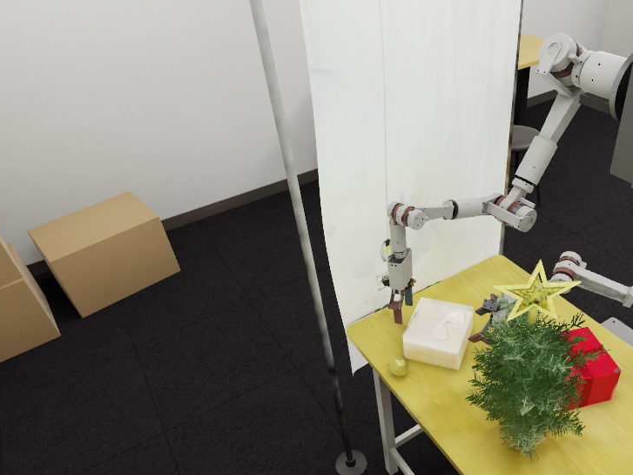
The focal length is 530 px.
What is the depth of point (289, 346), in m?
2.56
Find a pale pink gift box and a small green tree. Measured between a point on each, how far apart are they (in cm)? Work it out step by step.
Pale pink gift box: at (437, 333), depth ≈ 140.0 cm
Small green tree: at (536, 390), depth ≈ 106.7 cm
Gap across the image ≈ 19.3 cm
Depth gap = 140.0 − 106.7 = 33.3 cm
Distance = √(gap across the image² + depth gap²) = √(19.3² + 33.3²) = 38.5 cm
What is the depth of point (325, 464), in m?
2.06
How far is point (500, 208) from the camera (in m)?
1.43
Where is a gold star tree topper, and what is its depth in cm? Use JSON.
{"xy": [550, 292], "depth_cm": 94.5}
